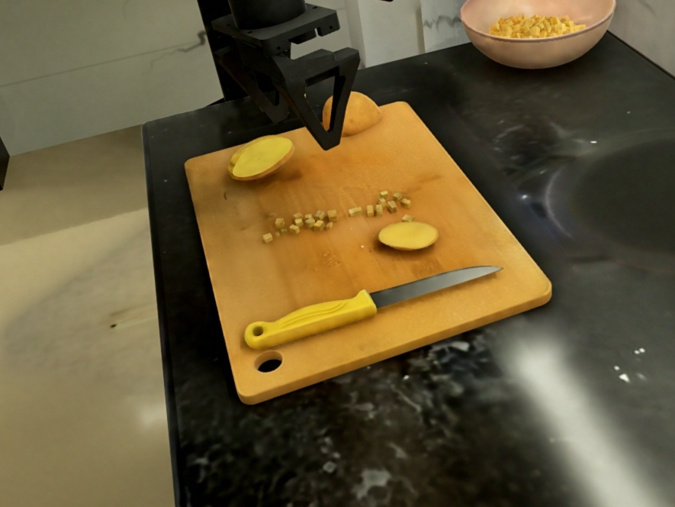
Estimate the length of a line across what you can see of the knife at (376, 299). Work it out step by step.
Physical size ~ 19.0 cm
Opposite edges: (244, 339), (491, 265)
Size in the image = sqrt((491 - 244)**2 + (339 - 265)**2) = 258 px
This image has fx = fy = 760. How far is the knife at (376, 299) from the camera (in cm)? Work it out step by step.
Depth = focal length * physical size / size in the image = 760 * 19.0 / 258 = 56.0 cm
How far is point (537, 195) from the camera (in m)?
0.667
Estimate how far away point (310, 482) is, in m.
0.464
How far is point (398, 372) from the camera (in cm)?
52.5
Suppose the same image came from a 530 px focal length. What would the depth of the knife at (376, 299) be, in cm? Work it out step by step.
Depth = focal length * physical size / size in the image = 530 * 19.0 / 258 = 39.0 cm
